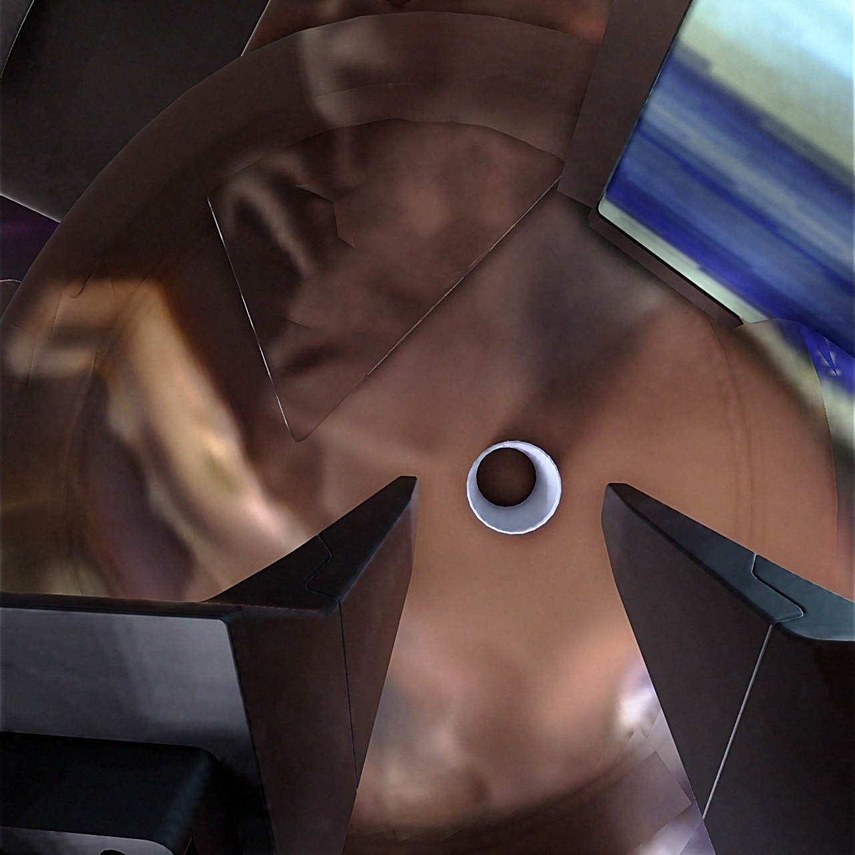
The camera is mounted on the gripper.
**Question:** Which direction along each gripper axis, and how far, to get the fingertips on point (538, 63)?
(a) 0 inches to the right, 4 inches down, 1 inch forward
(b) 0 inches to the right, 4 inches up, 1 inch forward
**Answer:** b

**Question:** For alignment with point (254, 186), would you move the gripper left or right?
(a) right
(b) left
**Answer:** b

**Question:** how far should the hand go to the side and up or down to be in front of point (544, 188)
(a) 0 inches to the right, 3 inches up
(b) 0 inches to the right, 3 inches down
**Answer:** a

